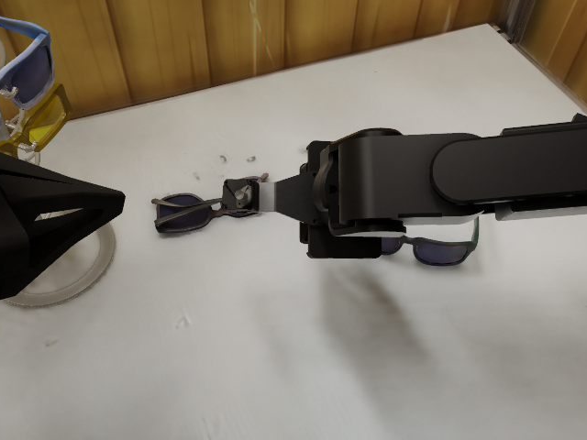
Please tell me the depth of the blue framed sunglasses at (x=39, y=71) as seen from the camera. Roughly is fine. Tell me briefly. Roughly 0.51 m.
depth from camera for the display rack at (x=101, y=258)
Roughly is fine. Tell me briefly. Roughly 0.64 m.
How far from the green framed sunglasses at (x=456, y=249) is the blue framed sunglasses at (x=39, y=71)? Roughly is fine. Tell me briefly. Approximately 0.44 m.
How far from the camera would you say the dark sunglasses at (x=175, y=211) is? Roughly is fine. Tell me briefly. It's roughly 0.69 m from the lens.
how far away is the green framed sunglasses at (x=456, y=249) from the camera in this shot
Roughly is fine. Tell me briefly. The depth is 0.62 m.
